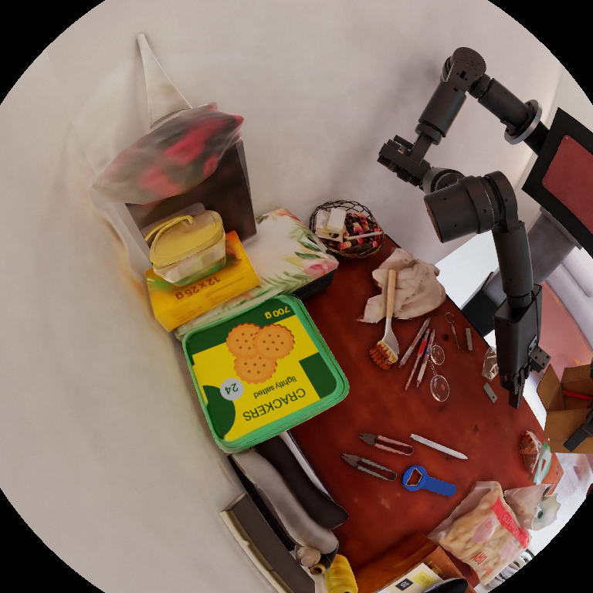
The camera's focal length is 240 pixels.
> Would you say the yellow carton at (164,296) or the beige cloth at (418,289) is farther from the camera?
The beige cloth.
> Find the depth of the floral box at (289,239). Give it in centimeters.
46.6cm.
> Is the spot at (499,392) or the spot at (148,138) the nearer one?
The spot at (148,138).
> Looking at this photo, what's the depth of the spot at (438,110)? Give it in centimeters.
34.6cm.
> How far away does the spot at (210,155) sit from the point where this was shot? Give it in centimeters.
24.8cm.
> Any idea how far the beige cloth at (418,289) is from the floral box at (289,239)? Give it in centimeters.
28.0cm.
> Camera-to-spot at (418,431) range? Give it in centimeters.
35.6cm.
